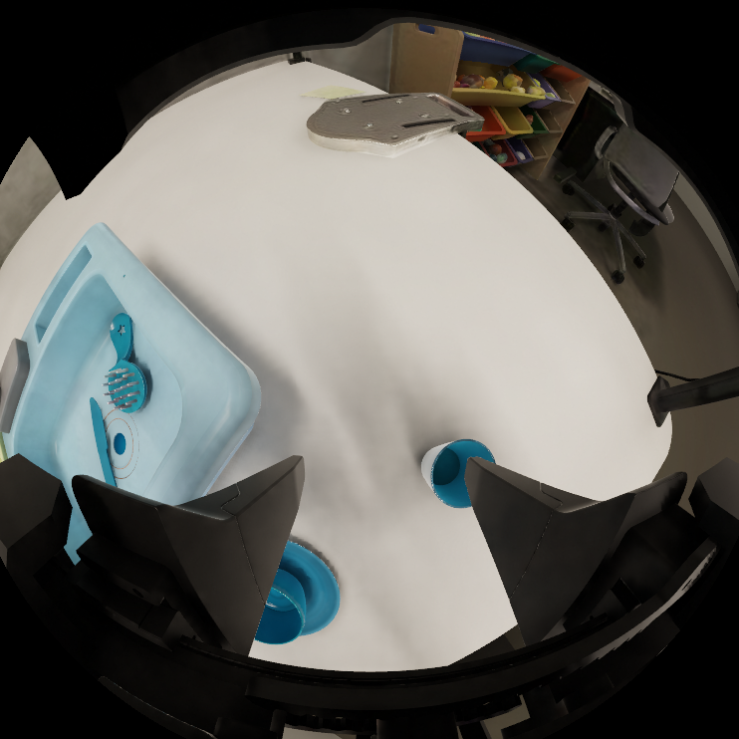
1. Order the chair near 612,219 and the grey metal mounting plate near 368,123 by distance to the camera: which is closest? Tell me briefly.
The grey metal mounting plate is closest.
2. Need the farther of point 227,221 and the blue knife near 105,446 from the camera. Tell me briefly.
Point 227,221 is deeper.
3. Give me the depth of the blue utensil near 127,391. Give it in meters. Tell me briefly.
Around 0.155m.
